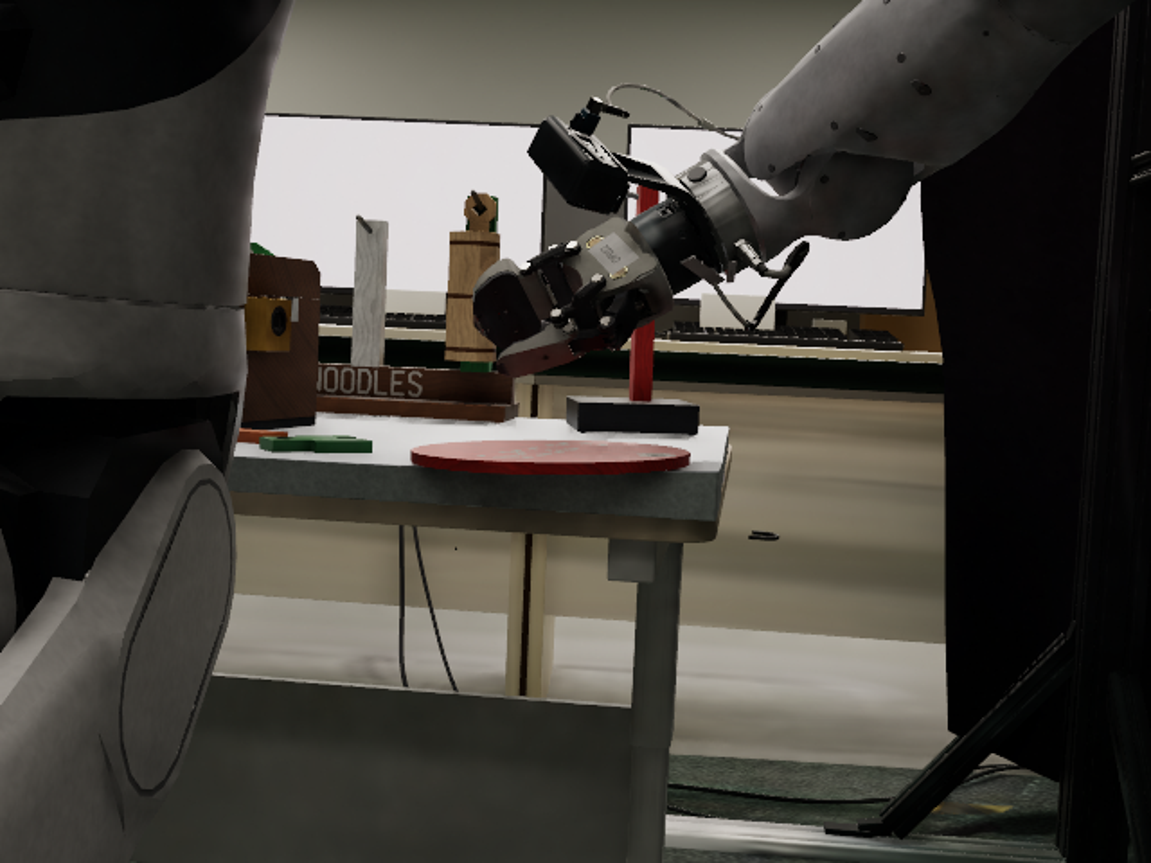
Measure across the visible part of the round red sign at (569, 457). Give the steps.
Real size ≈ 16.7 cm
Edges: (410, 457), (690, 457)
Size in the image = 690 - 410 = 280 px
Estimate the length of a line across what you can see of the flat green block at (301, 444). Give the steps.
Real size ≈ 7.1 cm
Edges: (259, 444), (372, 444)
Size in the image = 372 - 259 = 113 px
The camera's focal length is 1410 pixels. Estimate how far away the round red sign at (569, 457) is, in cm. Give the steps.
Depth = focal length * real size / size in the image = 1410 * 16.7 / 280 = 84.1 cm
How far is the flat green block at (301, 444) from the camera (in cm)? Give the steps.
Depth = focal length * real size / size in the image = 1410 * 7.1 / 113 = 88.6 cm
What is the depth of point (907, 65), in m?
0.780
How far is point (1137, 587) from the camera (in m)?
1.923
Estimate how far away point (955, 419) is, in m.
1.985
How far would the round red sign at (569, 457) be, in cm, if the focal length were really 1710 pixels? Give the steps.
Depth = focal length * real size / size in the image = 1710 * 16.7 / 280 = 102.0 cm
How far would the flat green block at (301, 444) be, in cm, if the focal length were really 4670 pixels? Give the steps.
Depth = focal length * real size / size in the image = 4670 * 7.1 / 113 = 293.4 cm
